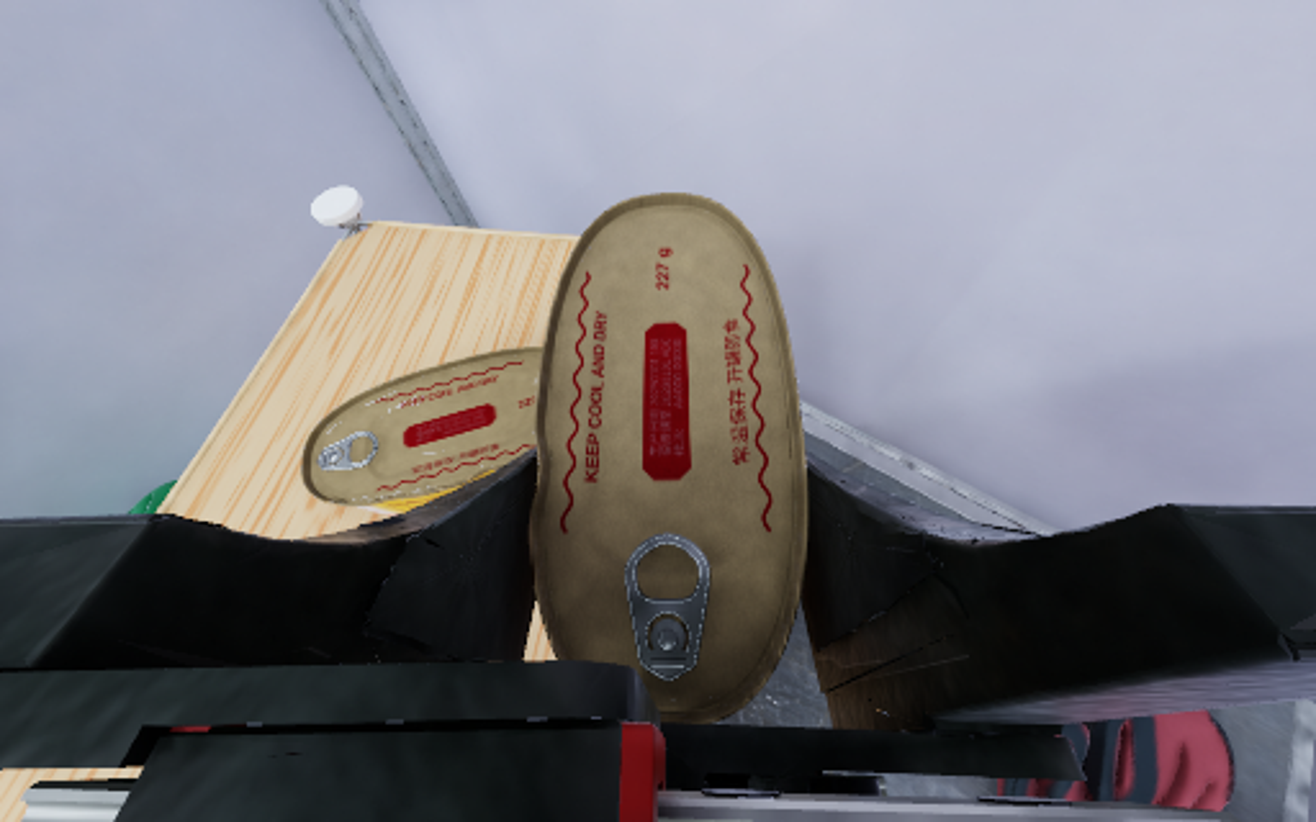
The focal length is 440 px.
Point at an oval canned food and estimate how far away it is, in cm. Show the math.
Pixel: (643, 468)
Edges: (537, 458), (807, 458)
Apparent size = 807 - 537 = 270 px
Physical size ≈ 7.1 cm
Depth = focal length × physical size / apparent size = 440 × 7.1 / 270 = 11.6 cm
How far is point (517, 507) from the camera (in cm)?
11.2
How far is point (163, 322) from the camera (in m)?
0.527
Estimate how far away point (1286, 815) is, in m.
0.404
